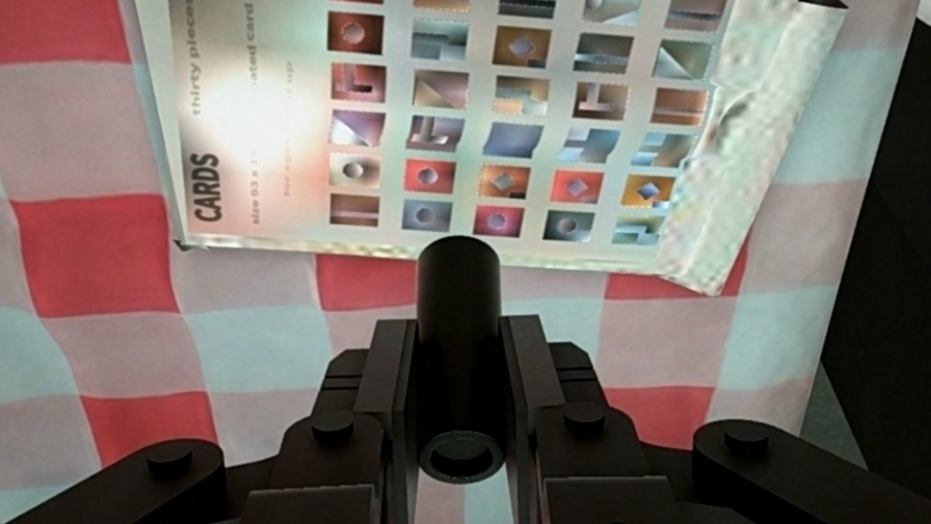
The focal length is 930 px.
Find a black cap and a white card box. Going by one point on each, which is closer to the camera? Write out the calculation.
Black cap: at (470, 401), depth ≈ 14.3 cm
White card box: at (498, 37), depth ≈ 21.0 cm
Comparison: 14.3 < 21.0
Closer: black cap
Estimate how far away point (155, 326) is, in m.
0.275
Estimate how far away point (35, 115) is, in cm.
23.3
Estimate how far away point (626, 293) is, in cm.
27.0
